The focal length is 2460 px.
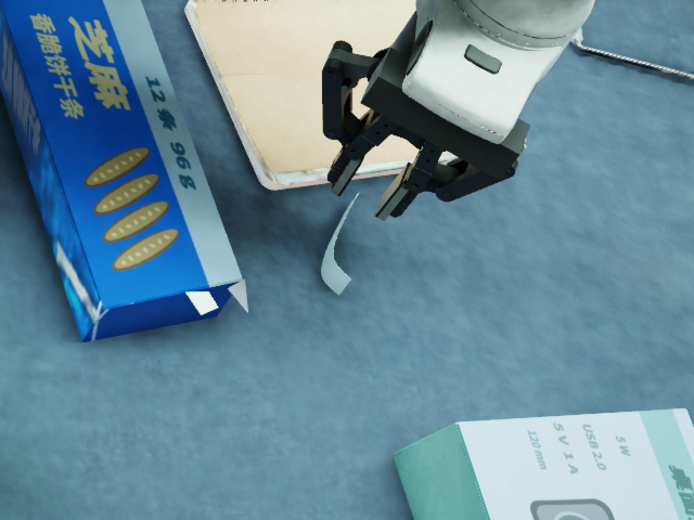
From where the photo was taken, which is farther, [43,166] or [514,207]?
[514,207]

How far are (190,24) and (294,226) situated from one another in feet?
0.531

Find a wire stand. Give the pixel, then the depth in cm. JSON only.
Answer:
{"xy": [635, 62], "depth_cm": 176.6}

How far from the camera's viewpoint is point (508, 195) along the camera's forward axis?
1.649 m

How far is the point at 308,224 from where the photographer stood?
1.561 meters

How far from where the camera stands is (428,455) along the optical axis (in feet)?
4.764

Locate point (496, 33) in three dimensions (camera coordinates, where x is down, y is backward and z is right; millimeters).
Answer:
(-124, -1346, 82)

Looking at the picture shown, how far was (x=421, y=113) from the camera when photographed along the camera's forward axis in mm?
1359

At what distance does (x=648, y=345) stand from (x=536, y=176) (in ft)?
0.463

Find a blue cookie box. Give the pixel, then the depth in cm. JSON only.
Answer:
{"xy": [125, 133], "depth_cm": 147.7}

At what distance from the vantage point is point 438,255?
159.3 cm

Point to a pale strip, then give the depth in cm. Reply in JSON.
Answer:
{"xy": [331, 274], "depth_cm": 153.3}

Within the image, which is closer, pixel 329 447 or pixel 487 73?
pixel 487 73

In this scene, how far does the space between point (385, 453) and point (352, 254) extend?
5.71 inches

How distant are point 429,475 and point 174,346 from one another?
0.170m

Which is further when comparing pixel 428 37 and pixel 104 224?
pixel 104 224

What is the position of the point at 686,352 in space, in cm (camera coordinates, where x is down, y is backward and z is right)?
(6.2, -163.7, 22.6)

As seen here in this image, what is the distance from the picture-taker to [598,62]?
1761 millimetres

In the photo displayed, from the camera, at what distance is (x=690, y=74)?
1781 millimetres

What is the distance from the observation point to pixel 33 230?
1.467 meters
